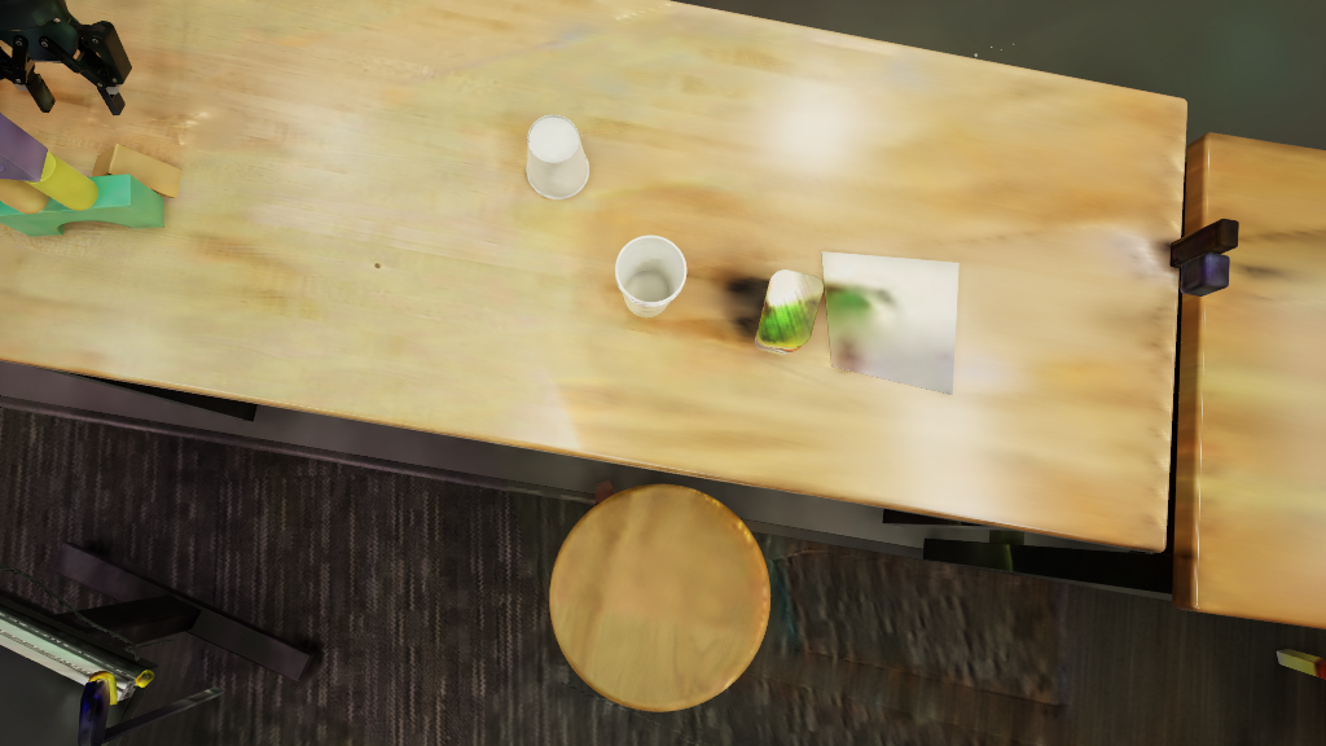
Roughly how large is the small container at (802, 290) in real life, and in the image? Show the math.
Physical size ≈ 9.0 cm
Edge pixels: (780, 349), (800, 272)
Size in pixels = sqrt((800 - 780)^2 + (349 - 272)^2) = 80 px
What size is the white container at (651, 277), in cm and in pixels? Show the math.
Physical size ≈ 7.9 cm
Edge pixels: (623, 247), (674, 299)
Size in pixels = sqrt((674 - 623)^2 + (299 - 247)^2) = 73 px
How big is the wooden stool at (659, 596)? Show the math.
Physical size ≈ 32.8 cm
Edge pixels: (637, 709), (682, 485)
Size in pixels = sqrt((682 - 637)^2 + (709 - 485)^2) = 228 px
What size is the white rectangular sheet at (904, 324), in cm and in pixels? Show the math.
Physical size ≈ 15.9 cm
Edge pixels: (827, 318), (955, 328)
Size in pixels = sqrt((955 - 827)^2 + (328 - 318)^2) = 128 px
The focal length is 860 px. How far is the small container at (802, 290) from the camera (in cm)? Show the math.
Depth = focal length * physical size / size in pixels = 860 * 9.0 / 80 = 96.8 cm
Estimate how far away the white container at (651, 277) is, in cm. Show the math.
Depth = focal length * physical size / size in pixels = 860 * 7.9 / 73 = 93.1 cm
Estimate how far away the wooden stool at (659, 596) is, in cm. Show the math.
Depth = focal length * physical size / size in pixels = 860 * 32.8 / 228 = 123.7 cm
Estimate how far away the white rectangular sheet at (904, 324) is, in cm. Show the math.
Depth = focal length * physical size / size in pixels = 860 * 15.9 / 128 = 106.8 cm
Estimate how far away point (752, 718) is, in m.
1.87
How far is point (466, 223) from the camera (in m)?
1.04
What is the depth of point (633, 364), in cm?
102.7
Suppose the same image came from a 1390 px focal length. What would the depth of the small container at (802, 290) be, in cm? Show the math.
Depth = focal length * physical size / size in pixels = 1390 * 9.0 / 80 = 156.4 cm
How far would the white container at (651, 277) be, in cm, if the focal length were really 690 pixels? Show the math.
Depth = focal length * physical size / size in pixels = 690 * 7.9 / 73 = 74.7 cm
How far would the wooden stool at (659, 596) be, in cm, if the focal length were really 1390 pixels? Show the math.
Depth = focal length * physical size / size in pixels = 1390 * 32.8 / 228 = 200.0 cm
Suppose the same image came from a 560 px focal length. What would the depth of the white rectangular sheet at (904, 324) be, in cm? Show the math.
Depth = focal length * physical size / size in pixels = 560 * 15.9 / 128 = 69.6 cm
